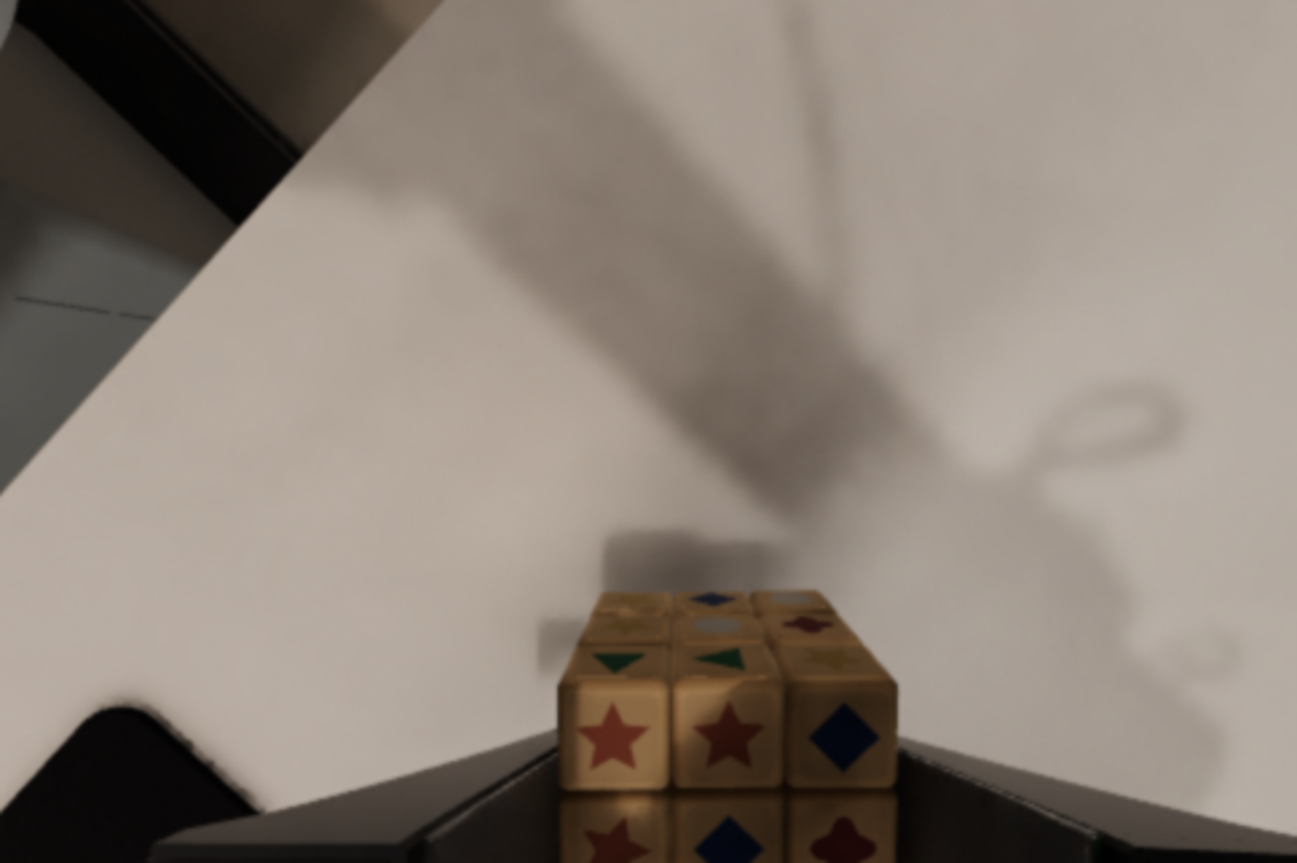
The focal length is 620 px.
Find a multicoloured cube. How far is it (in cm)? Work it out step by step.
Location: (687, 834)
Opposite edges: (560, 797), (897, 797)
Apparent size = 897 - 560 = 337 px
Physical size: about 5.6 cm
Distance from the camera = focal length * physical size / apparent size = 620 * 5.6 / 337 = 10.3 cm
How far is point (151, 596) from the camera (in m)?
0.198
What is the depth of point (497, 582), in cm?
19.7
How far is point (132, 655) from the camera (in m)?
0.199
